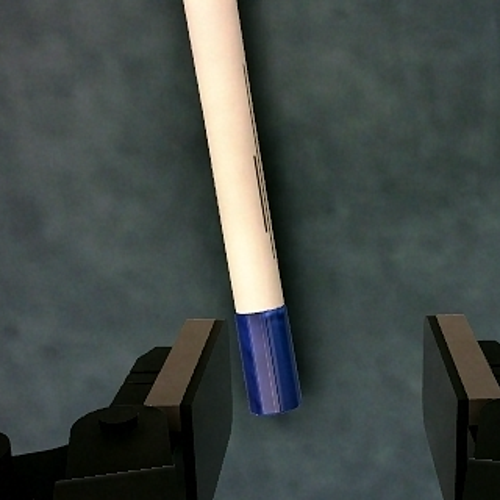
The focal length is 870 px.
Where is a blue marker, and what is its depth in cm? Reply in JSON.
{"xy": [227, 80], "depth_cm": 24.4}
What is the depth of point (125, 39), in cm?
25.7
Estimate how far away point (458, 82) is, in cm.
26.1
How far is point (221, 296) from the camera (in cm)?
26.4
